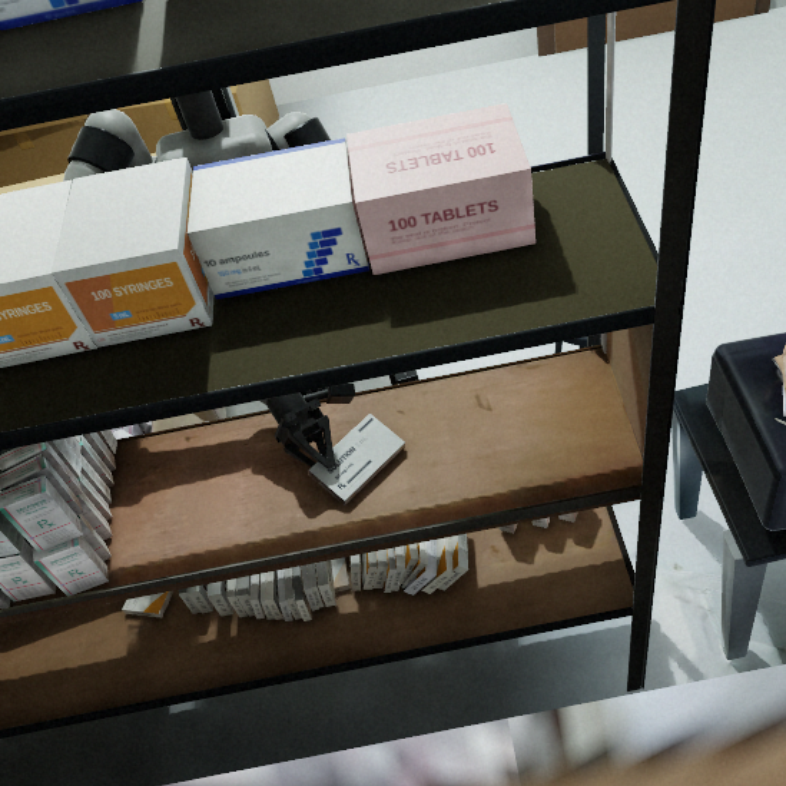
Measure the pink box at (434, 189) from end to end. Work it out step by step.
Physical size ≈ 21.7 cm
Endpoints: (355, 205), (531, 171)
Apparent size = √((531 - 355)² + (205 - 171)²) = 179 px
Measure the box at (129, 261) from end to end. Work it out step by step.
Physical size ≈ 23.0 cm
Endpoints: (112, 172), (144, 339)
Apparent size = √((144 - 112)² + (339 - 172)²) = 170 px
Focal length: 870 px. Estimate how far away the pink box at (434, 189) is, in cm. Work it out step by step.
Depth = focal length · physical size / apparent size = 870 · 21.7 / 179 = 105.5 cm
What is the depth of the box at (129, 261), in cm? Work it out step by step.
Depth = focal length · physical size / apparent size = 870 · 23.0 / 170 = 117.7 cm
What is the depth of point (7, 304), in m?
1.046
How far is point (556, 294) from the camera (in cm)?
107.8
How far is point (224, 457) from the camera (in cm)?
148.3
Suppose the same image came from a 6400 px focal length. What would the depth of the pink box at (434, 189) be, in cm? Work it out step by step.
Depth = focal length · physical size / apparent size = 6400 · 21.7 / 179 = 775.9 cm
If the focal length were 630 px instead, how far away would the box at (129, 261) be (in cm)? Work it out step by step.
Depth = focal length · physical size / apparent size = 630 · 23.0 / 170 = 85.2 cm
